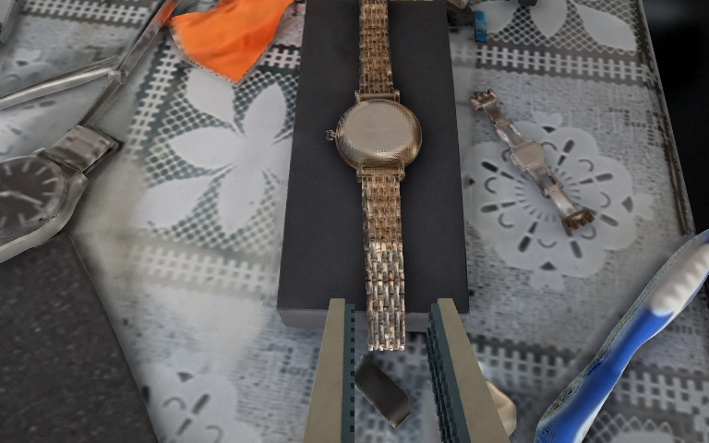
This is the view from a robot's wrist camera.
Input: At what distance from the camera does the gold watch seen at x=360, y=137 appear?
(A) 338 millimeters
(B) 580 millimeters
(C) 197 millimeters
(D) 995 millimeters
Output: C
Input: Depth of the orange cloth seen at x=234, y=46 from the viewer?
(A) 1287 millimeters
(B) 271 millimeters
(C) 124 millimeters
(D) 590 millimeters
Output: B
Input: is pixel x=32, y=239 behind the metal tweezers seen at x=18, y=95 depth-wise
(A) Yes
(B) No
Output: B
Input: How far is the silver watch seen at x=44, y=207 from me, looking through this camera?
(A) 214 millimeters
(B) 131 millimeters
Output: A
